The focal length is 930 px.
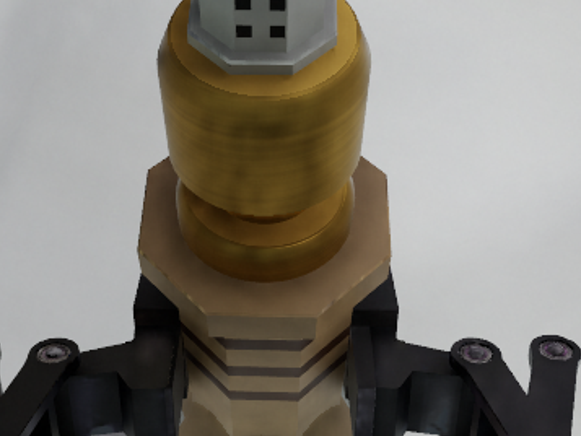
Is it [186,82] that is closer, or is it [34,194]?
[186,82]

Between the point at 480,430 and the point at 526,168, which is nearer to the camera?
the point at 480,430

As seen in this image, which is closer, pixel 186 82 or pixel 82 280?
pixel 186 82

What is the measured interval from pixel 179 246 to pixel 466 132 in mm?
253

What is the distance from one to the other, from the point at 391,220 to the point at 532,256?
0.180 ft

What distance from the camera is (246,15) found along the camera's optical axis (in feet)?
0.31

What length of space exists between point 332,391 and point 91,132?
231 mm

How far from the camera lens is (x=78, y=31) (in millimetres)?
363

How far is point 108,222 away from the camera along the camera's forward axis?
35.1 centimetres

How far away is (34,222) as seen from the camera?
34.5 centimetres

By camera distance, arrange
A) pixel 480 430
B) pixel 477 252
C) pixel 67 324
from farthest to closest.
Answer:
pixel 477 252, pixel 67 324, pixel 480 430

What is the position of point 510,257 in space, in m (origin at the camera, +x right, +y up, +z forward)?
(0.083, -0.015, 0.353)

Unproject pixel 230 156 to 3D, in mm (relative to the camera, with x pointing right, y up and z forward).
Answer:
(-7, 7, 102)

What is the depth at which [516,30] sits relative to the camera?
0.35 metres

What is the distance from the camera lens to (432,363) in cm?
13.9

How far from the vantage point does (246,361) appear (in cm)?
13.6

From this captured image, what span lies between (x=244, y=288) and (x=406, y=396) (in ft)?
0.11

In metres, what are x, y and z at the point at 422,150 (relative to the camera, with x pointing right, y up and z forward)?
(0.051, 0.026, 0.361)

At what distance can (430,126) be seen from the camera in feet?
1.19

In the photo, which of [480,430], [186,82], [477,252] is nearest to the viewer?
[186,82]

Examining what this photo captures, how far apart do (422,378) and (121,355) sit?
0.149 ft

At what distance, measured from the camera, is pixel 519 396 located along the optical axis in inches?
5.05
